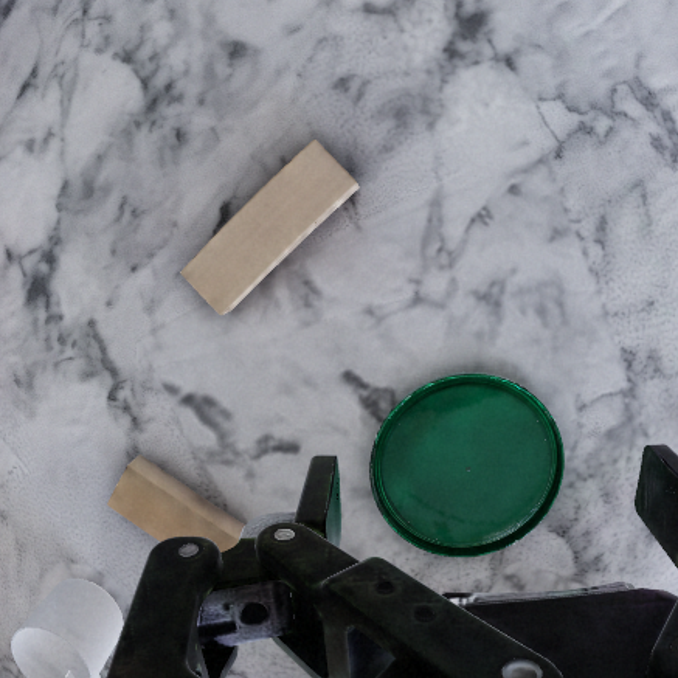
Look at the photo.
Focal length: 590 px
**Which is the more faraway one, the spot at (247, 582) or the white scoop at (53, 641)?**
The white scoop at (53, 641)

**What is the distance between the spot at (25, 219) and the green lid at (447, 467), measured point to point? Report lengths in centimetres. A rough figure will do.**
23 cm

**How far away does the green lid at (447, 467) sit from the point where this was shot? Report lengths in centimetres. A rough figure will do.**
25 cm

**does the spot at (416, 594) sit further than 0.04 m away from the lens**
Yes

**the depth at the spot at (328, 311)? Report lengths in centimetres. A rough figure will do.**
25 cm

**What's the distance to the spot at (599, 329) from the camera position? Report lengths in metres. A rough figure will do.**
0.24 m

